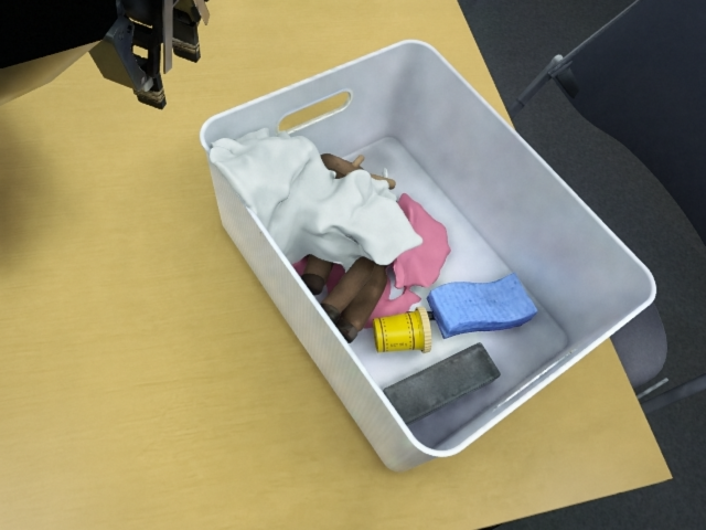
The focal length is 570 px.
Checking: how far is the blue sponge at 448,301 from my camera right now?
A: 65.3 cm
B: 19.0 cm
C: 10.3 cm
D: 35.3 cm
A
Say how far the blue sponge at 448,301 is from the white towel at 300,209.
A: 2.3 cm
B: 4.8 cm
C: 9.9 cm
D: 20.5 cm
D
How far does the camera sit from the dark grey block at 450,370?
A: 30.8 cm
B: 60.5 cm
B
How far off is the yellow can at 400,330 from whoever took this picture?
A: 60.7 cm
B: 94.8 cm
A
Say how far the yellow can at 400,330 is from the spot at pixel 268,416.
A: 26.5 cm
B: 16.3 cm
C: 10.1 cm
B
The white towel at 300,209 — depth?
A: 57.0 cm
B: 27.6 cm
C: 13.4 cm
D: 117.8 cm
A
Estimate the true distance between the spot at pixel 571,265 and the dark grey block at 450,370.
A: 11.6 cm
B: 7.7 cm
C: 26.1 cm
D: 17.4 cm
D
